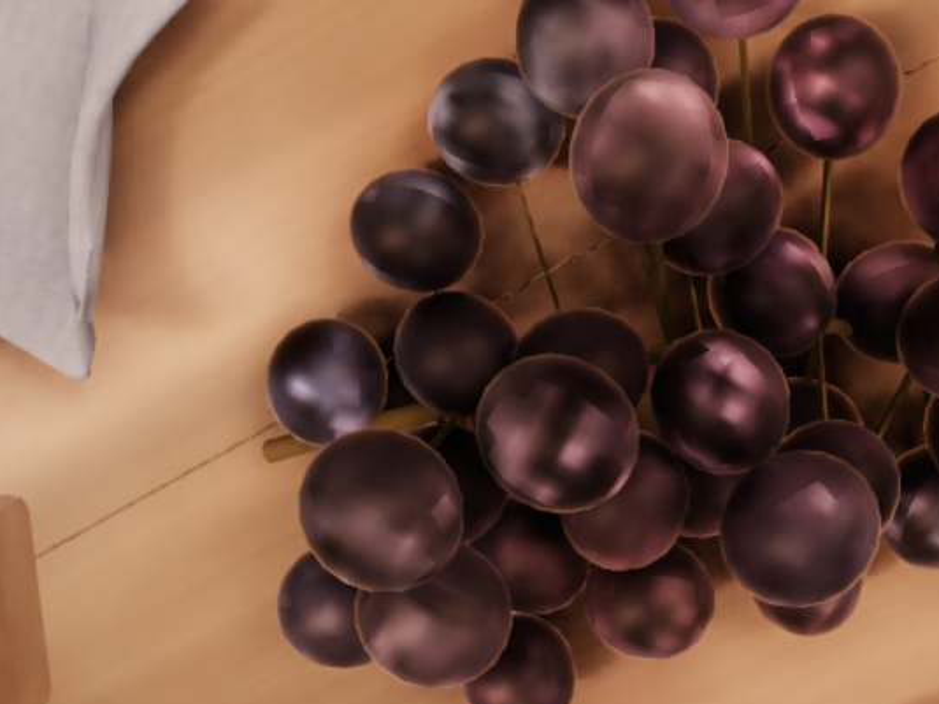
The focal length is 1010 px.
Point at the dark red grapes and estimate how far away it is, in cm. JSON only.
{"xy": [430, 576], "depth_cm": 11.8}
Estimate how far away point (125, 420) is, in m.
0.169
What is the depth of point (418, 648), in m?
0.120
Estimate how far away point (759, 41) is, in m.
0.155
